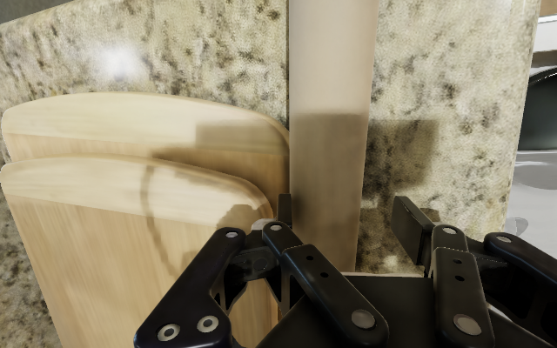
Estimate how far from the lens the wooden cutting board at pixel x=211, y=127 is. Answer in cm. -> 19.3 centimeters
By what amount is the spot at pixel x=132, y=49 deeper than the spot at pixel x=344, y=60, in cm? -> 8.7 centimeters
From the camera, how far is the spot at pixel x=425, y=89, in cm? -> 15.5 centimeters
